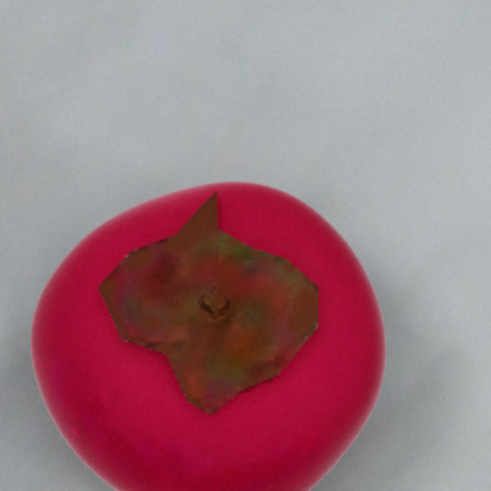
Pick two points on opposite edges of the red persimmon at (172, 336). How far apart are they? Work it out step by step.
True size ≈ 8.3 cm
Edge pixels: (31, 336), (386, 336)
Size in pixels = 386 - 31 = 355 px
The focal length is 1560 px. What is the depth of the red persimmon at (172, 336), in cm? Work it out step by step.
Depth = focal length × true size / size in pixels = 1560 × 8.3 / 355 = 36.5 cm
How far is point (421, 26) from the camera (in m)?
0.46
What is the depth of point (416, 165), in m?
0.44
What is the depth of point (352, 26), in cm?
45.3
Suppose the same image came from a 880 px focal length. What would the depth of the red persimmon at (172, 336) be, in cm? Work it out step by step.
Depth = focal length × true size / size in pixels = 880 × 8.3 / 355 = 20.6 cm
